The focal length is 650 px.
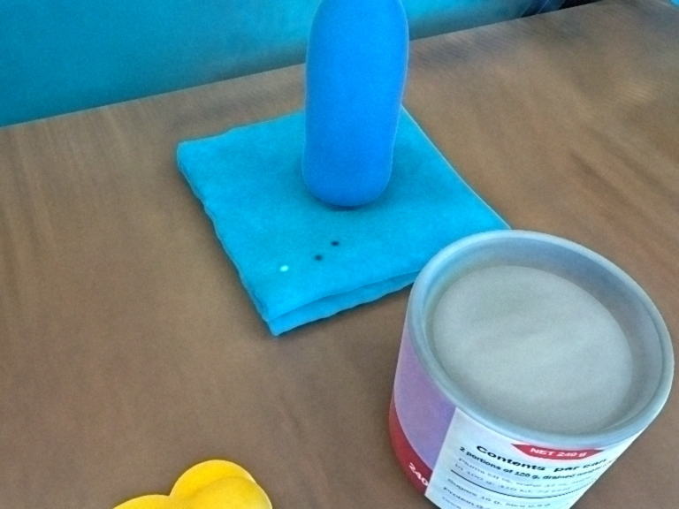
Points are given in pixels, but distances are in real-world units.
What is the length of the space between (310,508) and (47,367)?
9.7 cm

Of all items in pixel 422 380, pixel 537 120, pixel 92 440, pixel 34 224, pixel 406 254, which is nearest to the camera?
pixel 422 380

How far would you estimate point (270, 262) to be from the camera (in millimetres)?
226

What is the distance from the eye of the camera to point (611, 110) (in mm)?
329

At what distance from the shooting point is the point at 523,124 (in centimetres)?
31.6

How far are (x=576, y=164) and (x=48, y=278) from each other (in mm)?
228

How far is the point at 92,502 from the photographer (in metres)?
0.181

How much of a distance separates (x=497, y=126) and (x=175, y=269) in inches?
6.65

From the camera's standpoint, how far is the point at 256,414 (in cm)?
20.3

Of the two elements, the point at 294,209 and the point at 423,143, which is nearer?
the point at 294,209

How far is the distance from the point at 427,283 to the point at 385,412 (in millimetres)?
56

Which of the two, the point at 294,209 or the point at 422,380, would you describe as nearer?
the point at 422,380

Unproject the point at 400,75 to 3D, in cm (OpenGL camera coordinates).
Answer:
(2.0, 5.9, -21.3)

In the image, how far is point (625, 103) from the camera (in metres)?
0.333

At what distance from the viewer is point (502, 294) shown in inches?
7.02

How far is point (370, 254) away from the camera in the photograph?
0.748 feet

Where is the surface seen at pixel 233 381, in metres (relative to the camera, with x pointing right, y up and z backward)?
(-0.034, -0.041, -0.210)
